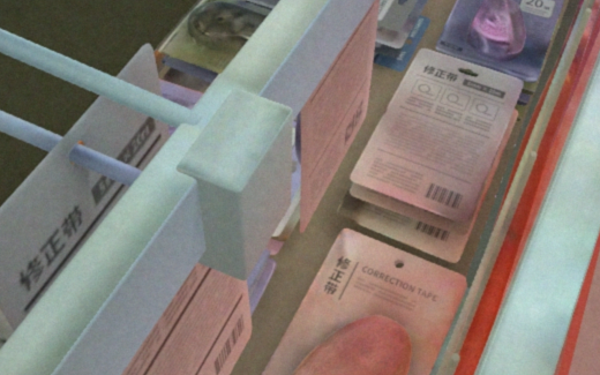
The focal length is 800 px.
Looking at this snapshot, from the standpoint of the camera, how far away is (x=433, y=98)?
597mm

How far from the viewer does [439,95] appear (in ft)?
1.965

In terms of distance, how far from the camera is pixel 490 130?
1.897 ft

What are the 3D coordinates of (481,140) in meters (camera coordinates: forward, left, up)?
(0.573, -0.131, 0.034)

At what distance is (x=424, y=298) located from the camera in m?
0.527

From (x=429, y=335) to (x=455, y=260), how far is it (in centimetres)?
6.4

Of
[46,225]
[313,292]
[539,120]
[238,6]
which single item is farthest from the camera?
[238,6]

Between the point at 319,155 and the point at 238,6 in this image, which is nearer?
the point at 319,155

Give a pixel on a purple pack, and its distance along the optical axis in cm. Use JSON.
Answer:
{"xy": [500, 8], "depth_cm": 65.8}

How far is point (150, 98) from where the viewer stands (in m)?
0.188

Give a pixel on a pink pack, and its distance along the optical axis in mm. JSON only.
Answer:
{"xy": [340, 328], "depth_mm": 501}

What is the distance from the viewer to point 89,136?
0.222 m

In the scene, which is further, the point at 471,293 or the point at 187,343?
the point at 187,343

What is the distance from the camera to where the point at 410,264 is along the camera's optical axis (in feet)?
1.780

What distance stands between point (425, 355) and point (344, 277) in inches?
2.95

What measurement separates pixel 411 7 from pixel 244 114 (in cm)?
52.9

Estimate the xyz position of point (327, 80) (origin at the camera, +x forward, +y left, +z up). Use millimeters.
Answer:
(328, -11, 44)

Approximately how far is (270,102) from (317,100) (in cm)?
13.8

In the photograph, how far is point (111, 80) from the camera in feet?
0.623
